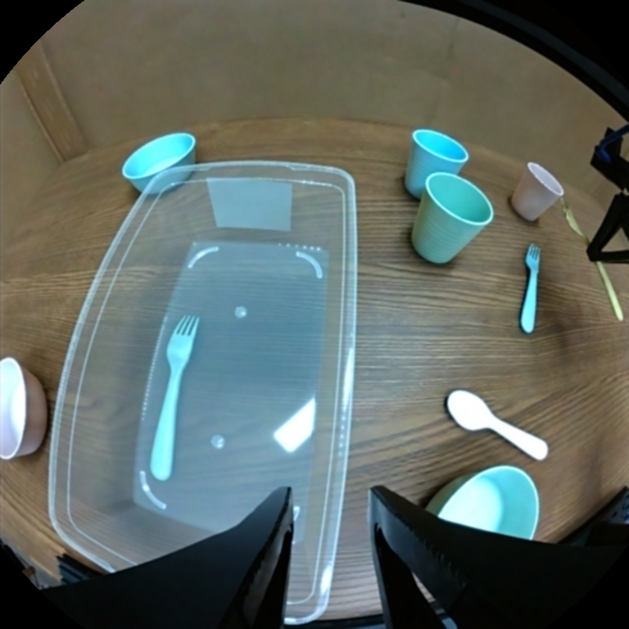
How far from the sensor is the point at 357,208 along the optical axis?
1.043 feet

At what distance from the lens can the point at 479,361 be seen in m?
0.240

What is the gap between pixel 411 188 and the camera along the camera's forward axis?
32.5 centimetres

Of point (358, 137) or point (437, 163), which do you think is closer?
point (437, 163)

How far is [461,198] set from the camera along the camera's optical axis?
0.831 ft

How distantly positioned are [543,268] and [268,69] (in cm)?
58.0

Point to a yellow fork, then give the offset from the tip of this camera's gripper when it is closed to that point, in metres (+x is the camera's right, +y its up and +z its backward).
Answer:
(613, 297), offset (0.306, 0.079, -0.081)

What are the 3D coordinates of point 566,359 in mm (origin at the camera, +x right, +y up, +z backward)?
(335, -60, -242)

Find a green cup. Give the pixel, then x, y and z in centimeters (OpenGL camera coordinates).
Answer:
(436, 228), at (11.9, 8.5, -23.5)

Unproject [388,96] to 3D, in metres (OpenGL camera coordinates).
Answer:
(0.145, 0.428, -0.390)

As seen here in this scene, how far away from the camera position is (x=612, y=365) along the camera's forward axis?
238mm

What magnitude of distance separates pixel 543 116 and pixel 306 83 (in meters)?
0.542

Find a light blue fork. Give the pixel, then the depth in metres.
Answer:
[529, 319], 0.255 metres

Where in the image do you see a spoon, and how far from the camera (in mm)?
(469,414), 215 mm

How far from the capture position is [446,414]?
0.217m

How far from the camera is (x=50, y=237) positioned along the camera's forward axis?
0.972 ft

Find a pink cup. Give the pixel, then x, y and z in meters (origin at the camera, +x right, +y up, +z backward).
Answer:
(531, 194), at (0.346, 0.192, -0.300)

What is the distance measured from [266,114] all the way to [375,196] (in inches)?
12.77

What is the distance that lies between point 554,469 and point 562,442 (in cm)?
3.5

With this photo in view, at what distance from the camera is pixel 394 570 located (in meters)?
0.047

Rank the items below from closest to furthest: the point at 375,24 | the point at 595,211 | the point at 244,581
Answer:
1. the point at 244,581
2. the point at 375,24
3. the point at 595,211

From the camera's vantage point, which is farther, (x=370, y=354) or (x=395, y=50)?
(x=395, y=50)
